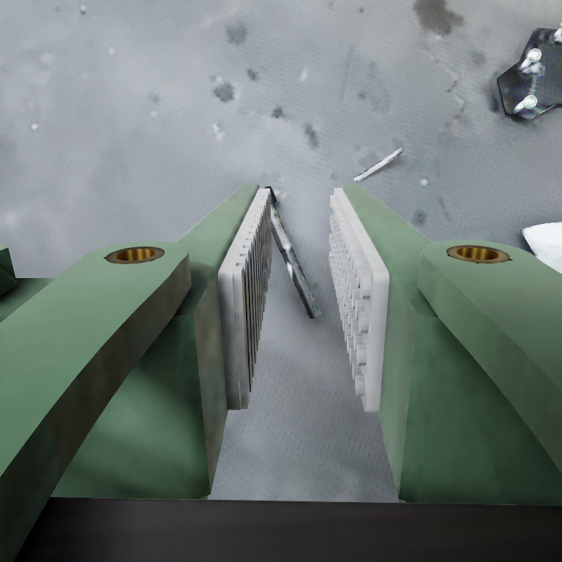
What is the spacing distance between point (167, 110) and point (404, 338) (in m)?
0.14

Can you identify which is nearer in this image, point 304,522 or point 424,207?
point 304,522

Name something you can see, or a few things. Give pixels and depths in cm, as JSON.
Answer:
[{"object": "metal rod", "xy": [302, 282], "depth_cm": 15.4}]

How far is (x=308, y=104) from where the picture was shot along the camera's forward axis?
16.4cm

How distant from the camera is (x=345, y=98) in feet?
0.54

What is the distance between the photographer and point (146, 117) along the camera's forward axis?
0.16m

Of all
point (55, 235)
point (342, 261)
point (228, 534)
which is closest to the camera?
point (228, 534)

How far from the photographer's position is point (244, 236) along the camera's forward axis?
0.07 m

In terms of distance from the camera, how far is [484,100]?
164 mm

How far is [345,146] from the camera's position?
163 millimetres

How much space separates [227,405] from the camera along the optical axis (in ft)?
0.21

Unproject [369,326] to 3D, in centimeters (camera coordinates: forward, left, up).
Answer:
(6.0, -1.2, -0.6)

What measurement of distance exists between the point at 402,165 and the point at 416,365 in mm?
131

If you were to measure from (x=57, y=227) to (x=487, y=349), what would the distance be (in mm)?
160

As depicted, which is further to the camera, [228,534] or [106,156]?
[106,156]

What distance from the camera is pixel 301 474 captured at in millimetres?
153

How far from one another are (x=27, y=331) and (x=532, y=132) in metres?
0.18

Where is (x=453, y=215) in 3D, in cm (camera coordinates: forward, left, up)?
(16.1, -6.2, 2.4)
